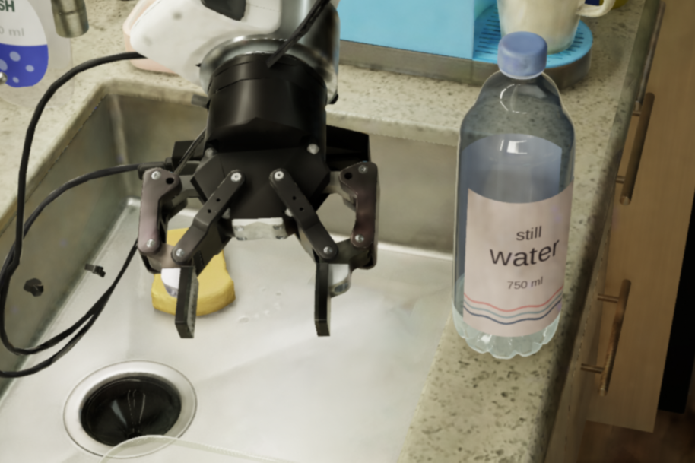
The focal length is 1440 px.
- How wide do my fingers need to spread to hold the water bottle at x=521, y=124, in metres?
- 0.08 metres.
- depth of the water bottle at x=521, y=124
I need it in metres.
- 0.94 metres.
